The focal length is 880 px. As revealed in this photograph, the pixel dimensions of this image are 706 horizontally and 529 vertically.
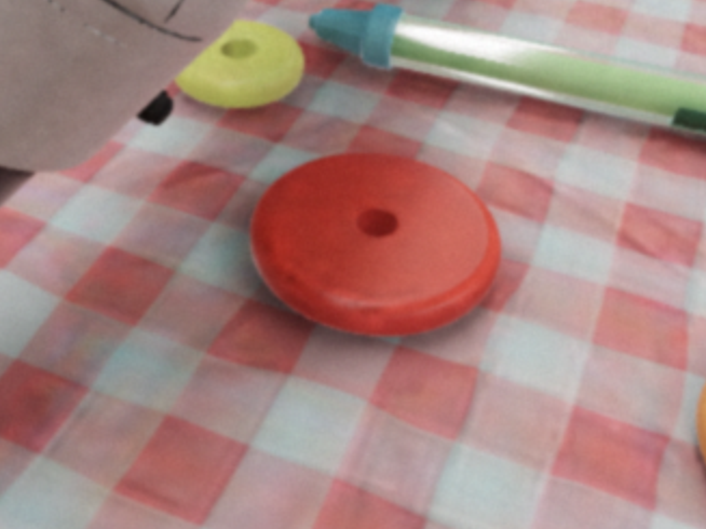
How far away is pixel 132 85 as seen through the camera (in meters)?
0.17

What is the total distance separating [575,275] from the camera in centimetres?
35.7

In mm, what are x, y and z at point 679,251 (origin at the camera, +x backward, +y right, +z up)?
(-375, 130, 5)

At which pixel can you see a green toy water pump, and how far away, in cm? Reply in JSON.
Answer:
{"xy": [620, 87], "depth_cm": 41.9}

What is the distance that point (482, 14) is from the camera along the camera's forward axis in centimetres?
51.1

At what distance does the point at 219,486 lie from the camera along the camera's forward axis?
0.27 meters

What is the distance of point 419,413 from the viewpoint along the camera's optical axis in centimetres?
30.0

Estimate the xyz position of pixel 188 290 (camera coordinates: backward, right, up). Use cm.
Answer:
(-33.4, -6.5, -1.0)

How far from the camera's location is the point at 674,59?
0.49 metres

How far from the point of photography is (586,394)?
0.31 meters

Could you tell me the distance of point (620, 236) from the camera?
0.38m

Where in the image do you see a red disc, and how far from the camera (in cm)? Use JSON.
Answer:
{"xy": [419, 236], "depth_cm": 34.2}
